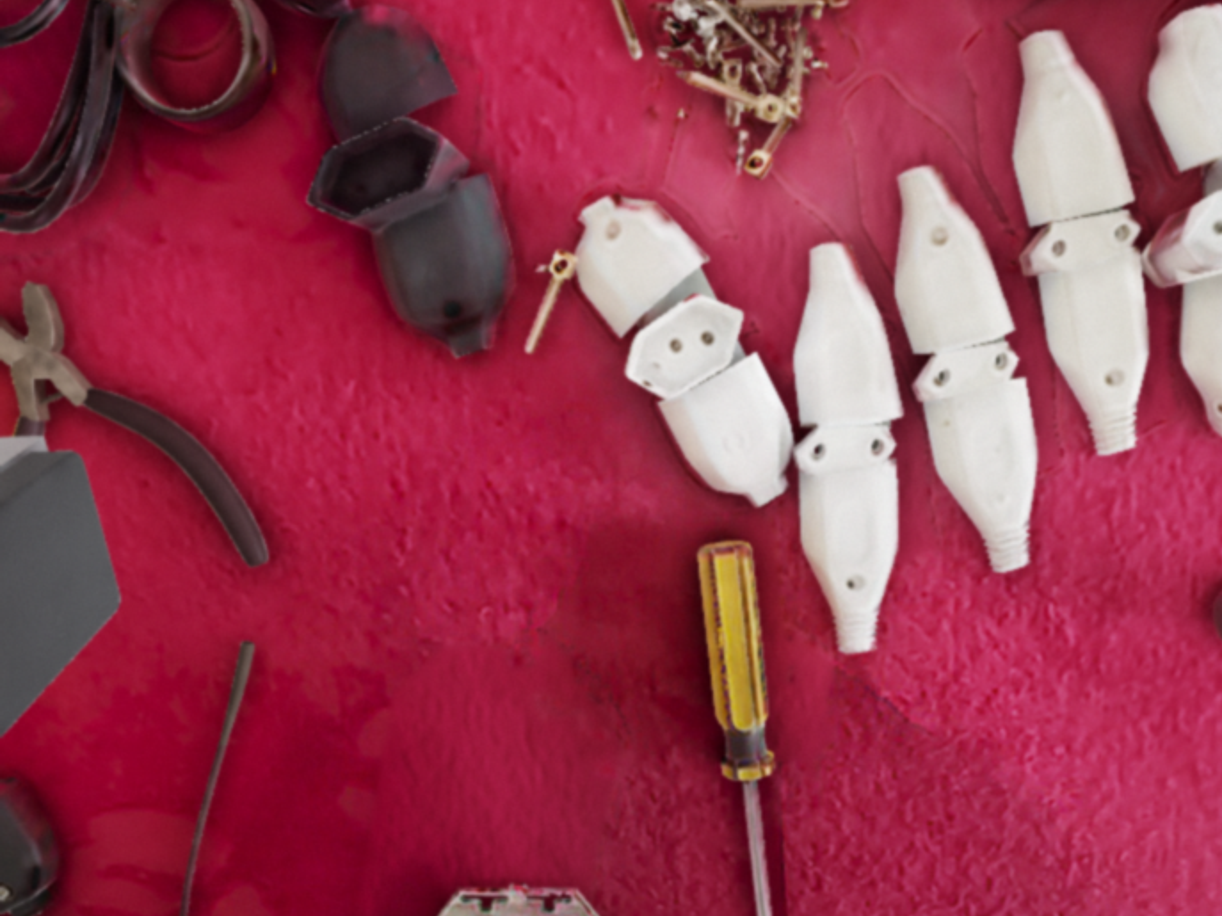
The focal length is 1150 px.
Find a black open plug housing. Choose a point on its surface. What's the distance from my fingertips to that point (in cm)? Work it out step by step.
Where the fingertips would meet: pixel (677, 516), depth ≈ 8.2 cm
Black open plug housing: pixel (426, 185), depth ≈ 31.9 cm
Ahead = object depth − fingertip depth = 31.9 − 8.2 = 23.7 cm
Right of the fingertips ≈ -7.1 cm
Down from the fingertips ≈ -10.6 cm
Total distance = √(ahead² + right² + down²) = √(23.7² + (-7.1)² + (-10.6)²) = 26.9 cm
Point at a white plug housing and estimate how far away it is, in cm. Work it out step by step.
Pixel: (956, 379)
Opposite edges: (921, 167), (1010, 570)
Apparent size = √((1010 − 921)² + (570 − 167)²) = 413 px
Real size ≈ 12.7 cm
Distance from the camera = focal length × real size / apparent size = 1150 × 12.7 / 413 = 35.4 cm
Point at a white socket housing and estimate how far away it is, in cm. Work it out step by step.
Pixel: (689, 321)
Opposite edges: (596, 201), (777, 496)
Apparent size = √((777 − 596)² + (496 − 201)²) = 346 px
Real size ≈ 10.5 cm
Distance from the camera = focal length × real size / apparent size = 1150 × 10.5 / 346 = 34.9 cm
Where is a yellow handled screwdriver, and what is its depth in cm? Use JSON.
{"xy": [724, 610], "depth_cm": 35.7}
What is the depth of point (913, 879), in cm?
39.1
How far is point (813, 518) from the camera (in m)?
0.363
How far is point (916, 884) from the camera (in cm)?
39.1
